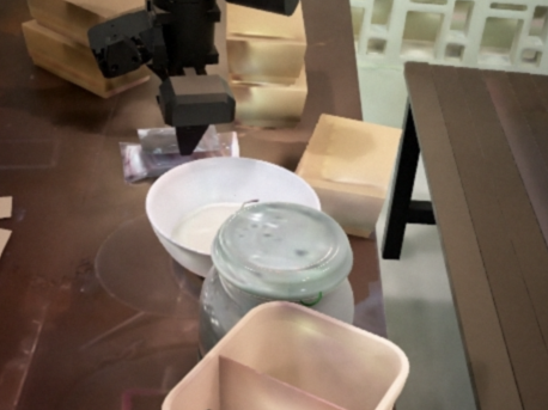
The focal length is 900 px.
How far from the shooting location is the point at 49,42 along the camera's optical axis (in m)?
1.011

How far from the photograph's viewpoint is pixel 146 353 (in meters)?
0.682

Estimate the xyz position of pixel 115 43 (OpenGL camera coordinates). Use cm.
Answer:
(-13.5, 13.7, -77.5)

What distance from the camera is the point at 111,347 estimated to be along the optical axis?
2.246 ft

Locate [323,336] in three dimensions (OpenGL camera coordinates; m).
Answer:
(0.029, -0.078, -0.534)

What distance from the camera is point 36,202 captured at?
2.733 ft

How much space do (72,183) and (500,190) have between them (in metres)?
0.766

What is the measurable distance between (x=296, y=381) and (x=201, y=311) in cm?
8.3

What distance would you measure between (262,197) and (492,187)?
690 mm

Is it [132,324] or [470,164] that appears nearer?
[132,324]

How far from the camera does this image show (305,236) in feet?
1.918

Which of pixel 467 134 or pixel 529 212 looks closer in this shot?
pixel 529 212

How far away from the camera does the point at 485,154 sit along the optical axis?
1.489 meters

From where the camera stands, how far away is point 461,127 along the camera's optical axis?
5.112ft

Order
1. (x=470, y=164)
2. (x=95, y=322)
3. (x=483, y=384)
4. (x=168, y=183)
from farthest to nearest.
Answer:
(x=470, y=164)
(x=483, y=384)
(x=168, y=183)
(x=95, y=322)

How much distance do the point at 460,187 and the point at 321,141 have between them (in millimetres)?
592

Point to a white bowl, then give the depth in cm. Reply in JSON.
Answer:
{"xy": [265, 184], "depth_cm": 81.3}

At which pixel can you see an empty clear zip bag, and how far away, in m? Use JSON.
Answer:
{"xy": [147, 138], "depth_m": 0.894}

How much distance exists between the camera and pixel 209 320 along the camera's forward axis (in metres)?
0.586
